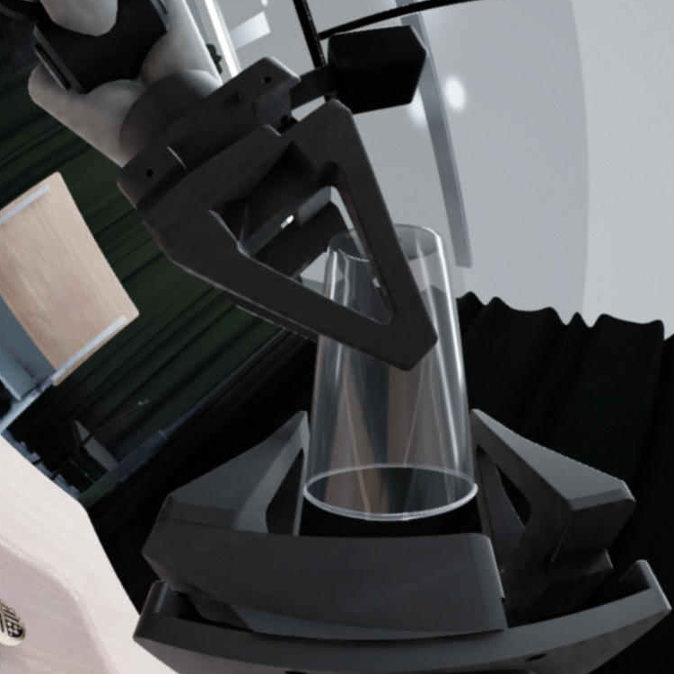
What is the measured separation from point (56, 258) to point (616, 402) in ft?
7.827

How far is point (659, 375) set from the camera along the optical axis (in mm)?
1171

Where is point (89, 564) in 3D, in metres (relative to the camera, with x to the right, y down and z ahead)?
(-0.301, 0.279, 0.357)

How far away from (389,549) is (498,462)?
0.060 meters

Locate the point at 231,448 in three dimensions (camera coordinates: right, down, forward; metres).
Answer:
(-0.483, 0.512, 1.717)

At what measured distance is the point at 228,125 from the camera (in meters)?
0.111

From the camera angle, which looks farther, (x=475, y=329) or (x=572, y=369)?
(x=475, y=329)

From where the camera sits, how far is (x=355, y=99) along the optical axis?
0.159 metres

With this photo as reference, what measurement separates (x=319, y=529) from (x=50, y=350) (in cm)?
147.6

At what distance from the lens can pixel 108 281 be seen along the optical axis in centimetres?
170.5

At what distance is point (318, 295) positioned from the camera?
4.26 inches

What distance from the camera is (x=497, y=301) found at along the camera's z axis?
1.791 m

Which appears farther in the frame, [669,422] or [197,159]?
[669,422]

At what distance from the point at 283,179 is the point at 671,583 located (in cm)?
140.8

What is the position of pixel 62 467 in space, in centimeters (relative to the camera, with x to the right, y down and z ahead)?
(-118.3, 57.9, 135.3)

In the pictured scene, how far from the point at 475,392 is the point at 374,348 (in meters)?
1.516

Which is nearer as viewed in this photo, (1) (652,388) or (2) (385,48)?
(2) (385,48)

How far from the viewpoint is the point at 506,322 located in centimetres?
173.5

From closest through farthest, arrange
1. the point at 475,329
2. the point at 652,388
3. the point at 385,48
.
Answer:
the point at 385,48 → the point at 652,388 → the point at 475,329

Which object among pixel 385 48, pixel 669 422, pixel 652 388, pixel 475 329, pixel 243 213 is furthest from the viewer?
pixel 475 329

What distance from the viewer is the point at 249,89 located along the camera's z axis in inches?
3.91

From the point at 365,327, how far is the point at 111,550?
6.456 feet

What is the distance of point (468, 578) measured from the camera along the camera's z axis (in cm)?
5.9
